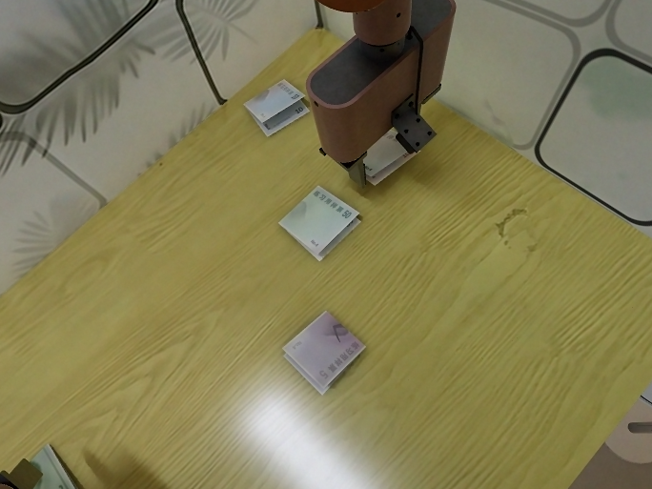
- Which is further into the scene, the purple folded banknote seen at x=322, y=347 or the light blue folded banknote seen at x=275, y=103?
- the light blue folded banknote
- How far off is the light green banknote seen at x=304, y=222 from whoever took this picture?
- 533 mm
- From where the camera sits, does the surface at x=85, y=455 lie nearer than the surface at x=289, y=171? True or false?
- true
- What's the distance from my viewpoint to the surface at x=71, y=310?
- 538 mm
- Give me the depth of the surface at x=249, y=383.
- 480 mm
